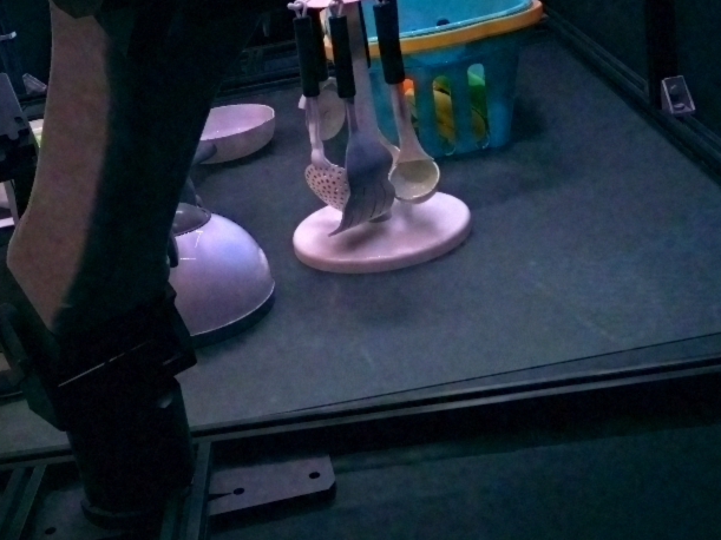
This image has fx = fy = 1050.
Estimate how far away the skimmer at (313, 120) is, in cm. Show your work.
True size: about 14.5 cm
Endpoints: (293, 28), (332, 207)
Apparent size = sqrt((332 - 293)^2 + (207 - 28)^2) = 183 px
Depth = focal length * true size / apparent size = 1050 * 14.5 / 183 = 83.2 cm
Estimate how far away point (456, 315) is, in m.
0.687
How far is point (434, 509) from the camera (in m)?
0.510
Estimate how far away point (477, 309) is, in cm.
68.9
